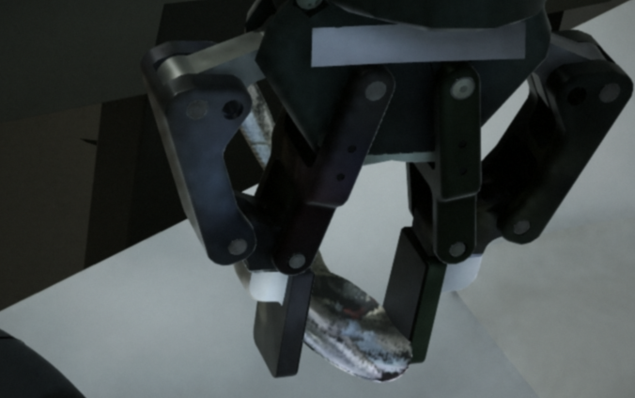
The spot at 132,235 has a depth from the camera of 1176 mm.
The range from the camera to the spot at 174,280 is 772 mm.
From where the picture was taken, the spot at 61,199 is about 2062 mm away.
